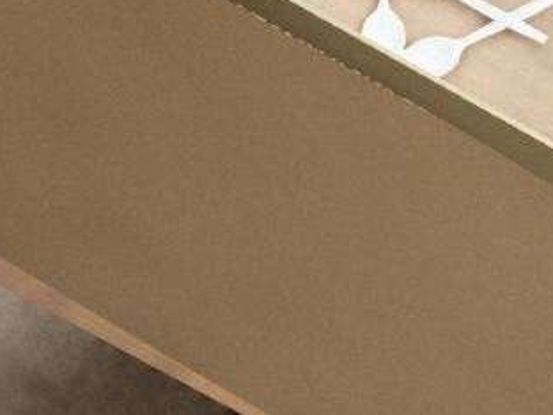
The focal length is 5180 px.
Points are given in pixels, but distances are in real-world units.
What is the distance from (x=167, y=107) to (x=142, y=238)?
29.3 cm

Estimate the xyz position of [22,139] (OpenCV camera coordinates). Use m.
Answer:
(-0.200, -0.054, 4.081)

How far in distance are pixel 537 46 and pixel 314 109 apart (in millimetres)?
783

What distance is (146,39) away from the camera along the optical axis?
3.748m

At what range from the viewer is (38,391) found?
5.105 m

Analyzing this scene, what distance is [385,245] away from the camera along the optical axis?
12.524 ft

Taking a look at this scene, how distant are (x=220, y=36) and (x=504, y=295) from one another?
11.64 inches

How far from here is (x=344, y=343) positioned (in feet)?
13.268

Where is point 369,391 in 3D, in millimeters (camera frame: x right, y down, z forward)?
(74, 145, 4104)

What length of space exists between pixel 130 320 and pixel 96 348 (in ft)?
2.716

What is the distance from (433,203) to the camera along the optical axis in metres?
3.693

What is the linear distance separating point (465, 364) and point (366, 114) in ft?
1.200

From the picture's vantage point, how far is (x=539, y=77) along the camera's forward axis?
4.416 metres

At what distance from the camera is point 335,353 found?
13.374 ft

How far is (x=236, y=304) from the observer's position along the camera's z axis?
13.492 ft

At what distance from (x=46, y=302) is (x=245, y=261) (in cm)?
36.6

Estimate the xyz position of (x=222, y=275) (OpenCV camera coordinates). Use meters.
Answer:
(-0.042, 0.054, 4.076)

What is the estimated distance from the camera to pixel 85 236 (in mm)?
4187
